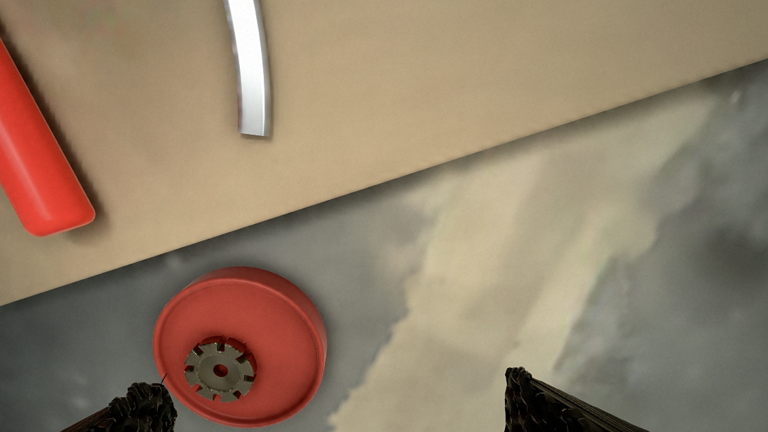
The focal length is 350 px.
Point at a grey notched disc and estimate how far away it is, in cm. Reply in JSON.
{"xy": [215, 348], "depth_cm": 17.8}
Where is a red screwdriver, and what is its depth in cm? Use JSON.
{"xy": [12, 119], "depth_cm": 12.9}
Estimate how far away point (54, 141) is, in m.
0.141
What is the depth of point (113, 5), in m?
0.133
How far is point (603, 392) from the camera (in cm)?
20.6
